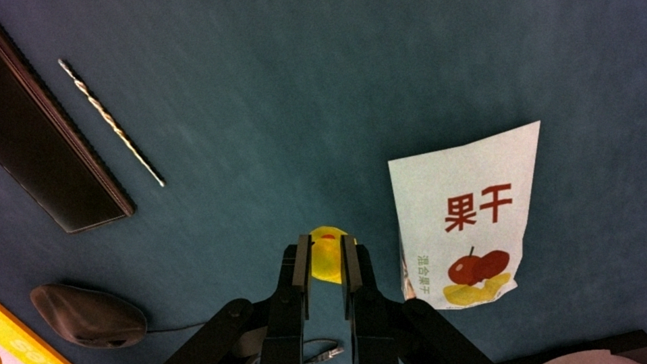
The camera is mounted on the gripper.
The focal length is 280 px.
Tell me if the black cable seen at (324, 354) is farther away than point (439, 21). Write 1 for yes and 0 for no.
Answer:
1
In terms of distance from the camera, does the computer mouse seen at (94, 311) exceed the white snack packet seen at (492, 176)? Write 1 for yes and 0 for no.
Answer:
1
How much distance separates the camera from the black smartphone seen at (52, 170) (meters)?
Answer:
Roughly 0.226 meters.
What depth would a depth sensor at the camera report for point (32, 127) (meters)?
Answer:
Roughly 0.210 meters.
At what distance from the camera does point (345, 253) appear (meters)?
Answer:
Roughly 0.134 meters.
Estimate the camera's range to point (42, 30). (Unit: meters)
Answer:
Roughly 0.189 meters.
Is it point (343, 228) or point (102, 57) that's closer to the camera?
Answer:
Point (102, 57).
